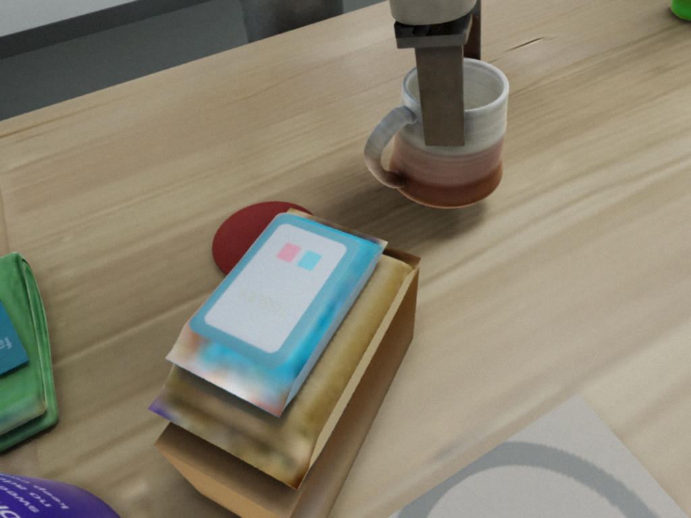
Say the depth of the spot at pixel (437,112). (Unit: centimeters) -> 32.0 centimetres
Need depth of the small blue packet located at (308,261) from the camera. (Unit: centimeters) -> 22.1 centimetres
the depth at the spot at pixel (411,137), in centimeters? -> 35.9 centimetres
